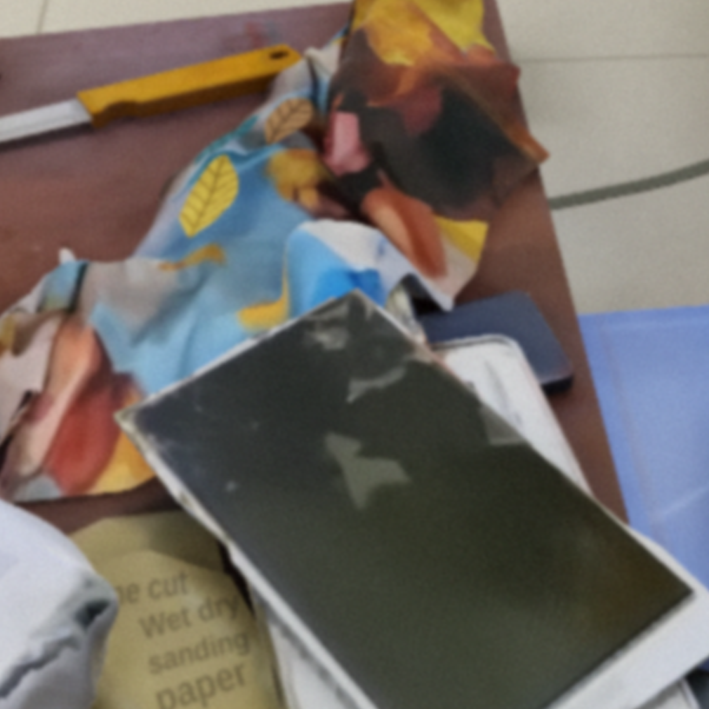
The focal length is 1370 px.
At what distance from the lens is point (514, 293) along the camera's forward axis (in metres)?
0.487

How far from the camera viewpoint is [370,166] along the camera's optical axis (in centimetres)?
53.1

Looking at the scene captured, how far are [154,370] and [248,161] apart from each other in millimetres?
115

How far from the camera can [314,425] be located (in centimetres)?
41.7

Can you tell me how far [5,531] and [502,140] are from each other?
27.9cm

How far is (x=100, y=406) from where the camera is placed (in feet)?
1.484

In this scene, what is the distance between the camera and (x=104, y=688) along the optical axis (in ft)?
1.245

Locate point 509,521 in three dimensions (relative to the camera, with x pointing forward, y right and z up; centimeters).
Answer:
(39.3, 4.5, -4.8)

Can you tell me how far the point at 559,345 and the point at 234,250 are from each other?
121 mm

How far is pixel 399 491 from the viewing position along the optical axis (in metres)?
0.400

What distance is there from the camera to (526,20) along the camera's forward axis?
0.945 metres

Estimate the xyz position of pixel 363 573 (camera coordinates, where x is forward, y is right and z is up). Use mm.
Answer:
(378, 3, -61)

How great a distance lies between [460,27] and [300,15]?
0.078 meters

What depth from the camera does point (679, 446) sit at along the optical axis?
472 millimetres

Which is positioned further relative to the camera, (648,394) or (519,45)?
(519,45)

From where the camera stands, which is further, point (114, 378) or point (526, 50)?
point (526, 50)

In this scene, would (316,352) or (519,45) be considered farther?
(519,45)
